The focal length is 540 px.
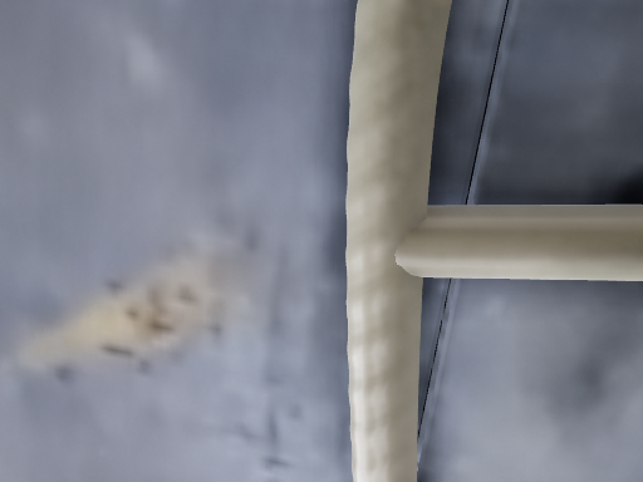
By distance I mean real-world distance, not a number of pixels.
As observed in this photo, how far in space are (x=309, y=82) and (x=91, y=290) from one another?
0.183 ft

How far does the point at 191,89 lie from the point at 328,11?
24mm

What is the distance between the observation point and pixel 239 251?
9.2 centimetres

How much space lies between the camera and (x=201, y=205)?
90 millimetres

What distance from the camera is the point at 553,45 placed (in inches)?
2.80

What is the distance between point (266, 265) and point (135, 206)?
2.4 centimetres

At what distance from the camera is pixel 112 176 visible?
3.55 inches

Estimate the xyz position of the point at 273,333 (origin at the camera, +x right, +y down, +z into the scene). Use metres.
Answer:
(-0.009, 0.016, 0.097)

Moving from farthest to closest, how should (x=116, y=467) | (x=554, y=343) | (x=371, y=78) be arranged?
(x=116, y=467) → (x=554, y=343) → (x=371, y=78)

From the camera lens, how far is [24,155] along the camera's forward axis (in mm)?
91

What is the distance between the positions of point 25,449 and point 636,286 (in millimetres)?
124

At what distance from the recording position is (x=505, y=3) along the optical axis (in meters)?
0.072

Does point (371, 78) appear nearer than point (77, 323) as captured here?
Yes

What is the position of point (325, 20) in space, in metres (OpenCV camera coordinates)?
(0.001, -0.031, 0.076)

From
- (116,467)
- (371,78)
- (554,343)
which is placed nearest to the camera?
(371,78)

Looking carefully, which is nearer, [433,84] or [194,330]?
[433,84]

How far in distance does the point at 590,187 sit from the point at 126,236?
2.94 inches

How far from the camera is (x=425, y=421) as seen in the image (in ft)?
0.322

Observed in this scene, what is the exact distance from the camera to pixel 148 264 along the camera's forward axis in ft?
0.313

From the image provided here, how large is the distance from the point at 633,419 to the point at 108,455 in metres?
0.101

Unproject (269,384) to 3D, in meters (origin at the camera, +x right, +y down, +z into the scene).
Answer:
(-0.010, 0.027, 0.101)

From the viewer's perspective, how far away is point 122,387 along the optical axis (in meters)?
0.107
